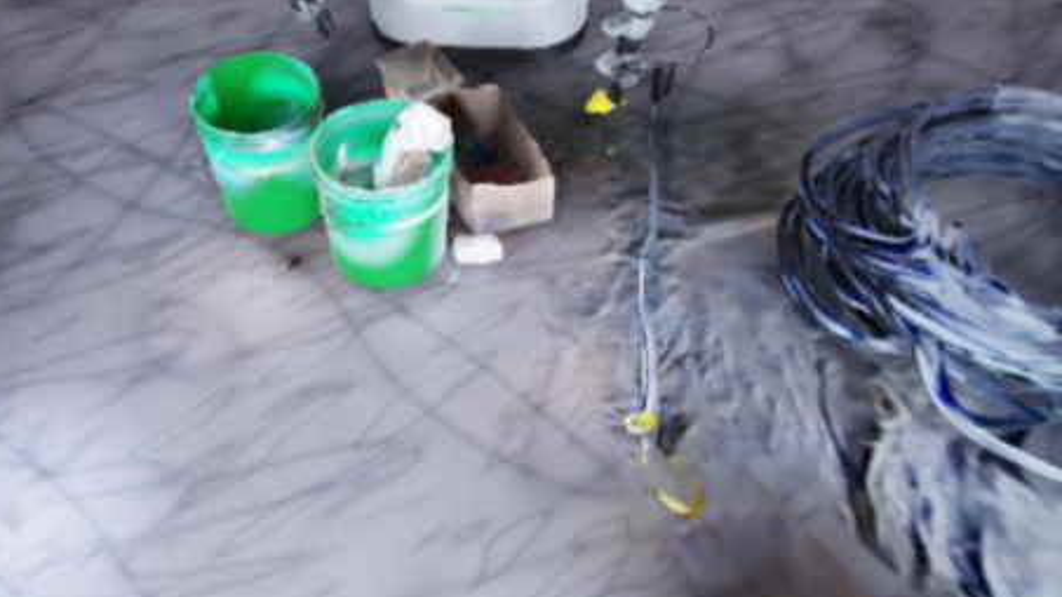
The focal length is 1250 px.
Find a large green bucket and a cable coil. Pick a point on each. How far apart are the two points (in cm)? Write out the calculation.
Large green bucket: at (247, 121), depth ≈ 301.8 cm
Cable coil: at (858, 186), depth ≈ 280.2 cm
Difference in the image plane ≈ 141.7 cm
Depth difference = 301.8 - 280.2 = 21.6 cm
Distance = sqrt(difference in the image plane^2 + depth difference^2) = sqrt(141.7^2 + 21.6^2) = 143.3 cm
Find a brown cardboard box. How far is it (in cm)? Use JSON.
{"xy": [489, 121], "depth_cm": 313.4}
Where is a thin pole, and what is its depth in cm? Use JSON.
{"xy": [640, 426], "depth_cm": 252.2}
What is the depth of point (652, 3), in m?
2.705
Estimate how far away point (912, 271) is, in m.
2.598
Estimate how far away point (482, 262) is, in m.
2.832
